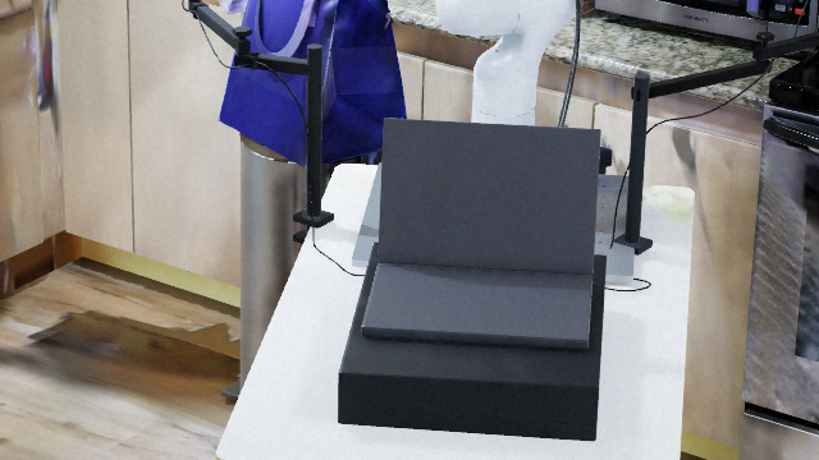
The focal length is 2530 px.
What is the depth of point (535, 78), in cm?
442.5
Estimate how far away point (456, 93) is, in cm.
520.2
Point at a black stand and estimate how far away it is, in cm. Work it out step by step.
Pixel: (512, 230)
Opposite edges: (379, 226), (594, 239)
Size in the image = sqrt((594 - 379)**2 + (239 - 226)**2) = 215 px
Physical size ~ 33.9 cm
Depth = focal length * physical size / size in the image = 2530 * 33.9 / 215 = 398.9 cm
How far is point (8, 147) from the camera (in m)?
5.72
